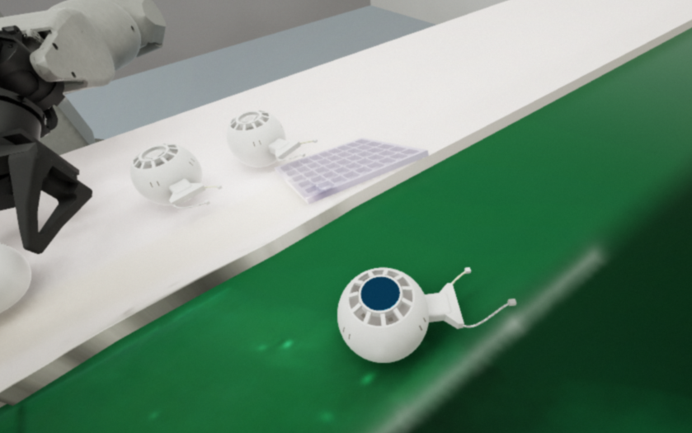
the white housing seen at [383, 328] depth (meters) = 0.21
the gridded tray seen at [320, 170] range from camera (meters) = 0.38
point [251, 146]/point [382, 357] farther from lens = point [251, 146]
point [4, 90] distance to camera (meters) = 0.35
